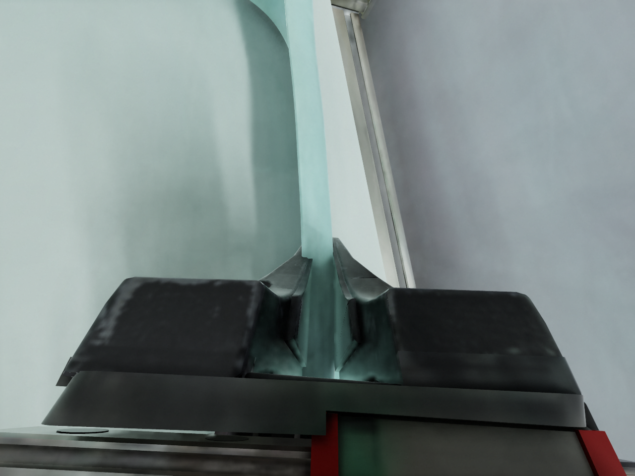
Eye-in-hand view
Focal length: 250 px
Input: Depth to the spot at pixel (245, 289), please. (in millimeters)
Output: 34 millimetres
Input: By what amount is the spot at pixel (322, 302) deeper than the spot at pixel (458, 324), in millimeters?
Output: 78 millimetres
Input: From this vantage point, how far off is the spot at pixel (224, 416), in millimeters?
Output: 25 millimetres
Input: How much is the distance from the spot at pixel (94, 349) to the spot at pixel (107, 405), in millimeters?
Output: 7 millimetres
